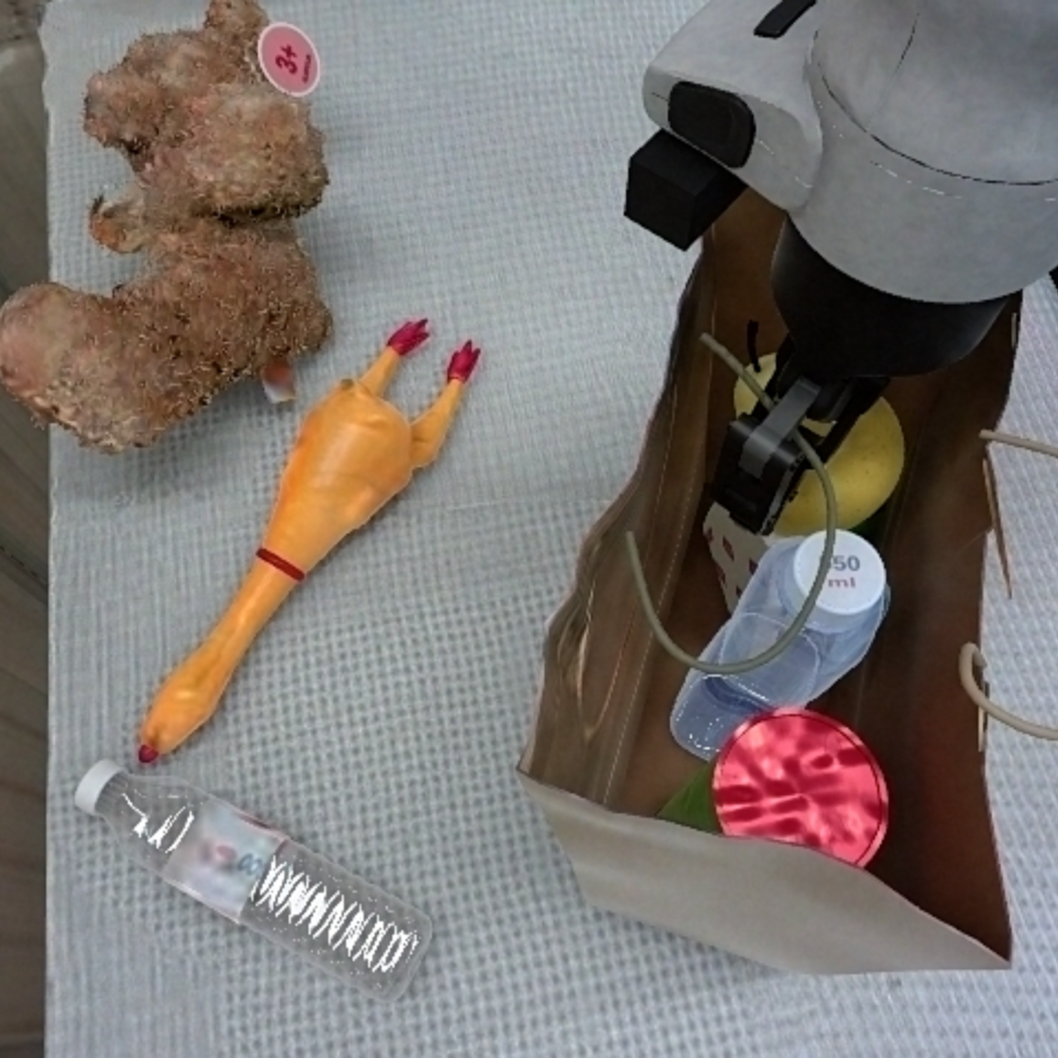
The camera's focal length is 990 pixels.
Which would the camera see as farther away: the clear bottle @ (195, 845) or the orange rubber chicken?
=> orange rubber chicken
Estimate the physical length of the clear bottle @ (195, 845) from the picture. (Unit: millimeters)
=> 196
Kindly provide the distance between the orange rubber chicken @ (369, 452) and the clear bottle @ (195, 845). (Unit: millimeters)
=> 243
